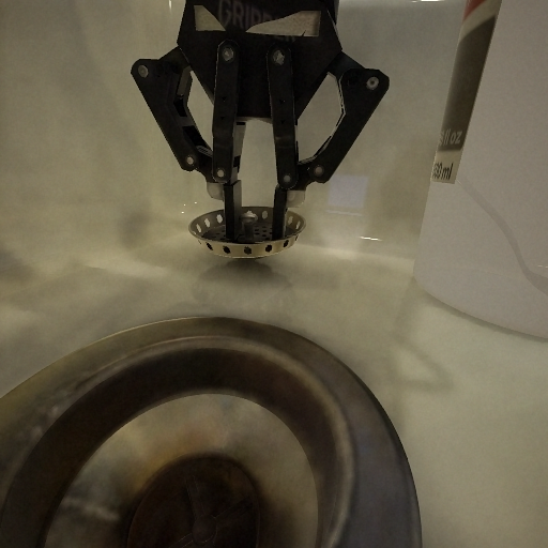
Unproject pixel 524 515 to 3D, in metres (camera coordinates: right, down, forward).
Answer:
(0.056, 0.054, 0.060)

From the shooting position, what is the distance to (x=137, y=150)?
0.724ft

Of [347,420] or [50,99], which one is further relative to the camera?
[50,99]

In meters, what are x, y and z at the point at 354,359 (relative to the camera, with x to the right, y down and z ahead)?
(0.033, 0.034, 0.110)

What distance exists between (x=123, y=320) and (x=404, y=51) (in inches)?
10.75

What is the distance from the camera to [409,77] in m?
0.22

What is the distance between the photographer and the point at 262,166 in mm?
263

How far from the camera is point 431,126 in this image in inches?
8.72

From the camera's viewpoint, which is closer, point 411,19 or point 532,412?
point 532,412

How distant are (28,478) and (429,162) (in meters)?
0.29

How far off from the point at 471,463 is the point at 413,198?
21.6cm

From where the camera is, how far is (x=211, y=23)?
0.430ft

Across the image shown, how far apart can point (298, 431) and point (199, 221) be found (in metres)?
0.15

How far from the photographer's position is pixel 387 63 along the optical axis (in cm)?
21.7

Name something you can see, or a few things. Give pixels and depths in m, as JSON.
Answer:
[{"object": "metal sink strainer", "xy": [248, 238], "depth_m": 0.195}]

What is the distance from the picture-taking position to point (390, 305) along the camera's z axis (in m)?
0.15

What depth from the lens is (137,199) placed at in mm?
226

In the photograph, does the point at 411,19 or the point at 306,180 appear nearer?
the point at 306,180
